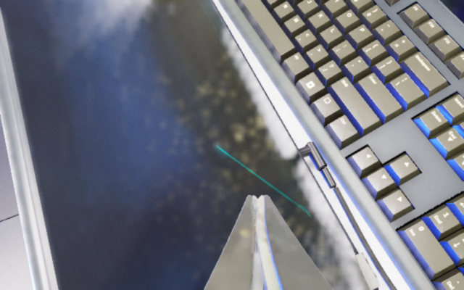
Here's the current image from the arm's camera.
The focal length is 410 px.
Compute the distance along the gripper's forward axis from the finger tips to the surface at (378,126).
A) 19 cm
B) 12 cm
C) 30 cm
A
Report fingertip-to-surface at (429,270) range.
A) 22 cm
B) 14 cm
A
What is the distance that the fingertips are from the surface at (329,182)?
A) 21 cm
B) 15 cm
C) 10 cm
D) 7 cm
A
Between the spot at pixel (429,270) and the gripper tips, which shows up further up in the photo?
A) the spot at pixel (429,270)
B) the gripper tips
B
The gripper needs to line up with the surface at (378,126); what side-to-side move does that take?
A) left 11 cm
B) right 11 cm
B
